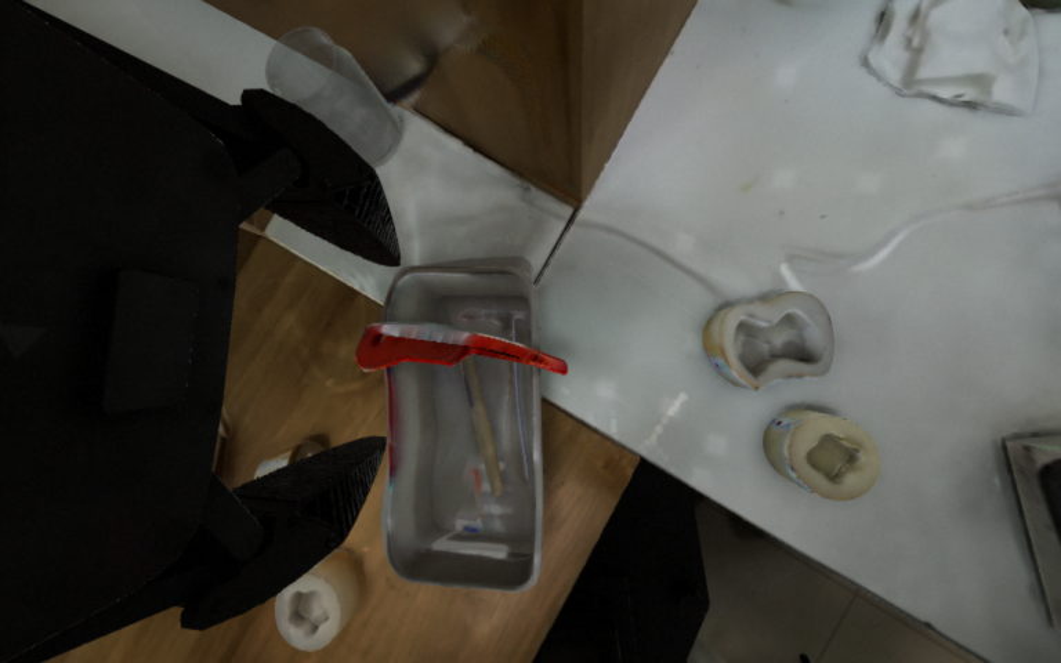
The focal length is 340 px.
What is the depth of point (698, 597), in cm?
67.4
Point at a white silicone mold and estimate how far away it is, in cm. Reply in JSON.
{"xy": [757, 328], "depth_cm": 29.0}
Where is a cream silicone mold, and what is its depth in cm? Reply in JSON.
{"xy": [821, 464], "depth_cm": 27.2}
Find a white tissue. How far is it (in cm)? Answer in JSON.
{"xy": [960, 36], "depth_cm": 28.6}
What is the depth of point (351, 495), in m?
0.13
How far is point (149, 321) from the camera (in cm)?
5.2
